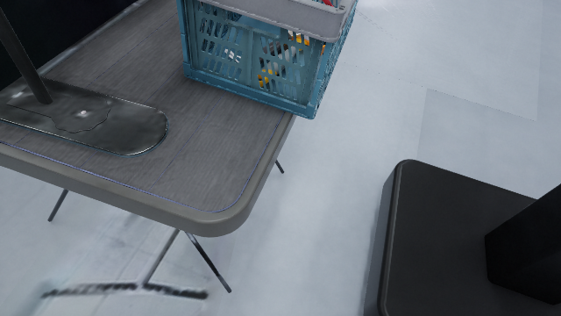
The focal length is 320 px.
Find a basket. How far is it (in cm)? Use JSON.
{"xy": [206, 58], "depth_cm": 47.6}
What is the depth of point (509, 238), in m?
0.828
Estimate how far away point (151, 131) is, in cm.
37.9
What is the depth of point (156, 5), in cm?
55.8
